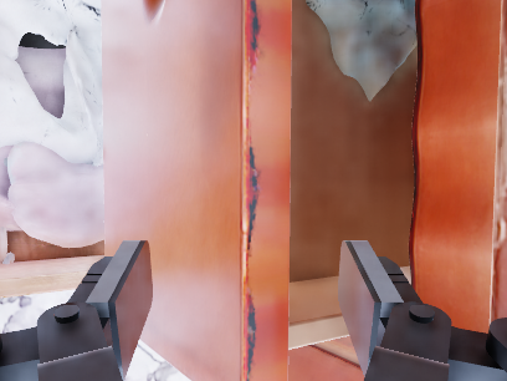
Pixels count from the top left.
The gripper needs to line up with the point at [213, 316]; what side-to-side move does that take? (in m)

0.011 left

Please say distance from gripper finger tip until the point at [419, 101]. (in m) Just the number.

0.097

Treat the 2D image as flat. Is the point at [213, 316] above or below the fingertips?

below

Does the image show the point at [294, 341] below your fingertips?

yes

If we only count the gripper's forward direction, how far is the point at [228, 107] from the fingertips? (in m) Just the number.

0.026

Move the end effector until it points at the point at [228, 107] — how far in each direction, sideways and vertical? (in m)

0.005 left and 0.045 up

